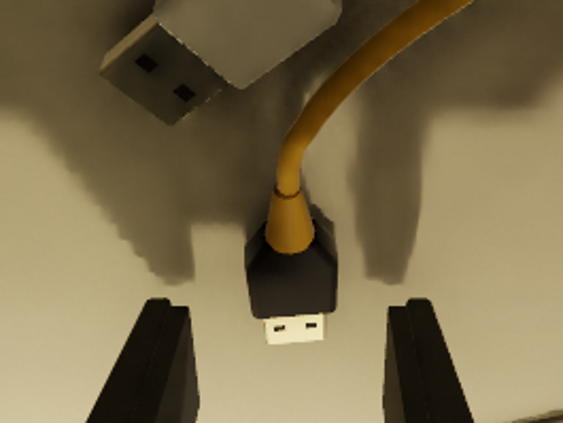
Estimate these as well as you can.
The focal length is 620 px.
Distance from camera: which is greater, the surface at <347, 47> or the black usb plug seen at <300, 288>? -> black usb plug seen at <300, 288>
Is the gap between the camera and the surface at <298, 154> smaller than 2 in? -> No.
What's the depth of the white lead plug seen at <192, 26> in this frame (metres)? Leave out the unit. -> 0.071
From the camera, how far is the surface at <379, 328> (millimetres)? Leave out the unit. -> 136
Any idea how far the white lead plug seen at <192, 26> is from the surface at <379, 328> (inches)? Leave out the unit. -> 3.4
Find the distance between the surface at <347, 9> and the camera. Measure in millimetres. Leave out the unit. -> 76
